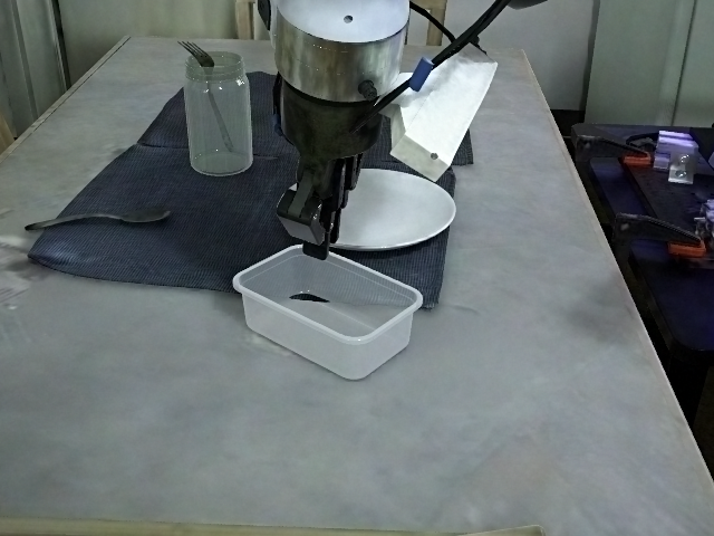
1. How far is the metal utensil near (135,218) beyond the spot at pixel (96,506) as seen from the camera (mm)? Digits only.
358
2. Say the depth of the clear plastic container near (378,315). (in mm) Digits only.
780
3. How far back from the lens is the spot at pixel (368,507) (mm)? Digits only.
591
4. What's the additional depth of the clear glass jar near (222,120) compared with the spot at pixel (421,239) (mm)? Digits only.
147
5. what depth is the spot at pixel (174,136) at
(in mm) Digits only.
1172
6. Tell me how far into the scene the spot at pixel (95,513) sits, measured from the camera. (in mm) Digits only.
585
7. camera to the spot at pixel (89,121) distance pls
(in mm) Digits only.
1225
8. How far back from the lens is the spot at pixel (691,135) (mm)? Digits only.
1125
